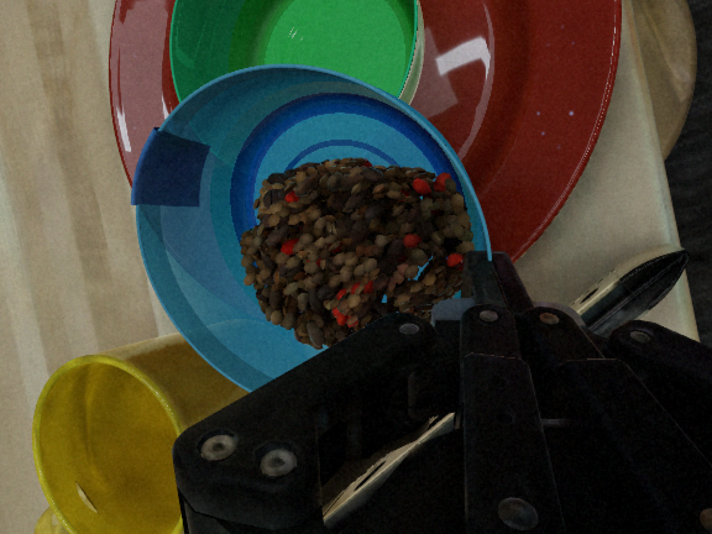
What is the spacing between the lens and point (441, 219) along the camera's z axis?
0.616ft

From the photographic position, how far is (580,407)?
0.092 metres

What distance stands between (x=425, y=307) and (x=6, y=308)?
34.4cm

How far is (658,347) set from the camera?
0.110 metres

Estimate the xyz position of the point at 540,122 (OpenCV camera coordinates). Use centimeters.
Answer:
(7.7, -6.0, 22.3)

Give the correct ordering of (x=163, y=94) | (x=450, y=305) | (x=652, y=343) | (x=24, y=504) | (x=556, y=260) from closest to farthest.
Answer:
(x=652, y=343) → (x=450, y=305) → (x=556, y=260) → (x=163, y=94) → (x=24, y=504)

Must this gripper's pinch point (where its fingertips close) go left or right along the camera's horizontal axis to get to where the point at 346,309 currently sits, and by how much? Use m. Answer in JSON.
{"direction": "left", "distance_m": 0.042}

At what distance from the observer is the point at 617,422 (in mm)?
83

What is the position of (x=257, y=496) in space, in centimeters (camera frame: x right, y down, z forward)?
(-1.4, 3.2, 7.8)

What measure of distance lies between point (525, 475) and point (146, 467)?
25.5 centimetres

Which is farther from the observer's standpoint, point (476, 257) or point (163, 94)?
point (163, 94)

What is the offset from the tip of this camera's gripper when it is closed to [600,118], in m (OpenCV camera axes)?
(0.056, -0.061, 0.042)

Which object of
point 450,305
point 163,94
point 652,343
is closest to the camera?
point 652,343

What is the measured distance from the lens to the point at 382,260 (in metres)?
0.199

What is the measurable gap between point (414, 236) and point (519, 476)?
12.2 cm

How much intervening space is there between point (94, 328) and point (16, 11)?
8.41 inches

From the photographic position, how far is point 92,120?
1.150 feet

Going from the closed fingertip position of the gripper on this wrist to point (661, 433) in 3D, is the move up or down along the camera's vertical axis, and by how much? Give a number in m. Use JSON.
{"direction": "down", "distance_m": 0.022}

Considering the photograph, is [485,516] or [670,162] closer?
[485,516]

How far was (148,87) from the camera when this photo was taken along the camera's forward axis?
0.305 metres

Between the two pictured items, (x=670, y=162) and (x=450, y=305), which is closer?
(x=450, y=305)

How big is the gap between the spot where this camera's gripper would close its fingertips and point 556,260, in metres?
0.093

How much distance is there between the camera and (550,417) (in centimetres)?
10.5

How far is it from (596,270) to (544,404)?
0.440 ft

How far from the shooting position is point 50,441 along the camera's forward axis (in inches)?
9.76

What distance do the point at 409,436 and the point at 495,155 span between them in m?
0.154

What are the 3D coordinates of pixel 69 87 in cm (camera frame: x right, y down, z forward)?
(-18.1, -11.4, 35.6)
